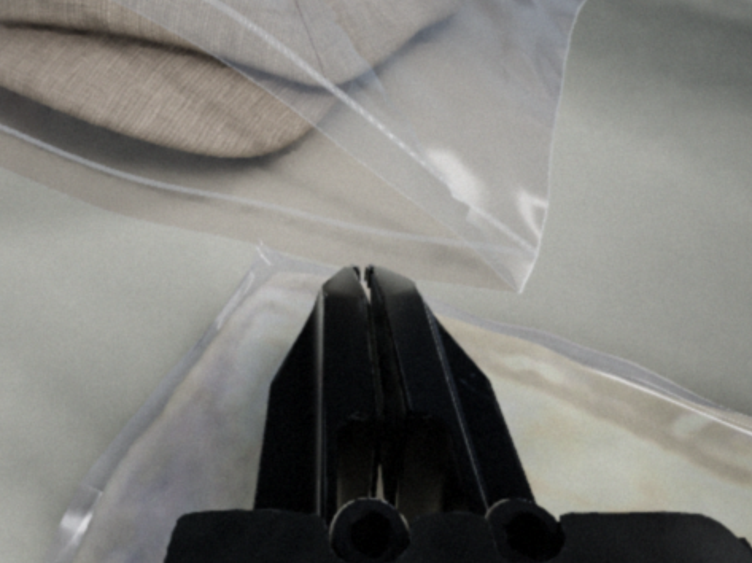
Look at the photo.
Prompt: How close are the fingertips to pixel (x=620, y=220), distance-wise?
Response: 0.095 m

Prompt: In this wrist-cam shot, is pixel (x=290, y=121) right of the fingers?
Response: no

Prompt: In the approach direction, what's the distance between the fingertips and pixel (x=290, y=121)?
Response: 0.070 m

